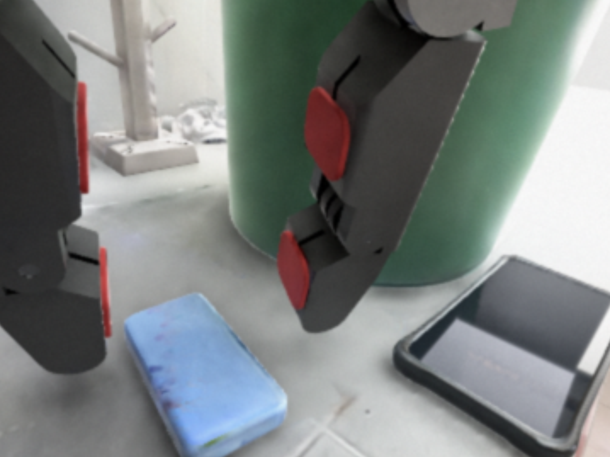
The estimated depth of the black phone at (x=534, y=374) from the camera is 240mm.
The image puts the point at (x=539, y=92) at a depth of 264mm.
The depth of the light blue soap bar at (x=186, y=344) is 217mm.
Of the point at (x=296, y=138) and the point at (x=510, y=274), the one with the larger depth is the point at (x=510, y=274).
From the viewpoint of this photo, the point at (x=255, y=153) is 302mm away.
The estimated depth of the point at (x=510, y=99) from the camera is 255mm.
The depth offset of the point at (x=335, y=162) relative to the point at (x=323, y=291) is -41mm.
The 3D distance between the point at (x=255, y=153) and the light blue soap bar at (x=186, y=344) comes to 142mm.
